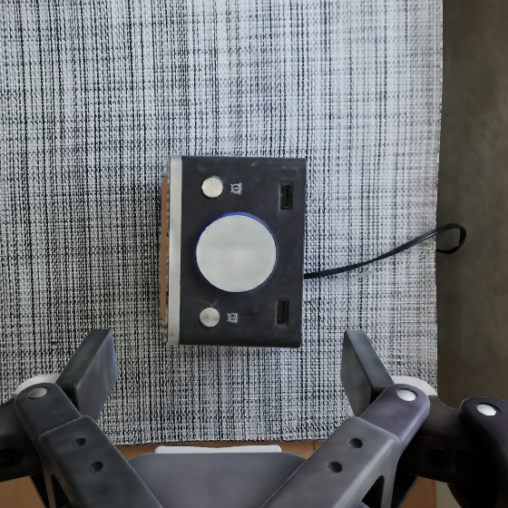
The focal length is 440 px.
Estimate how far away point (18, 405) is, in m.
0.113
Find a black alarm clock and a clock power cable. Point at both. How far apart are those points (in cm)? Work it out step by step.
Black alarm clock: at (210, 239), depth ≈ 21.3 cm
Clock power cable: at (314, 275), depth ≈ 27.9 cm
Offset across the image ≈ 6.5 cm
Depth offset = 27.9 - 21.3 = 6.6 cm
Distance = √(offset across the image² + depth offset²) = √(6.5² + 6.6²) = 9.3 cm
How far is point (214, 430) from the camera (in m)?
0.292
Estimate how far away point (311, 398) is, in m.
0.290
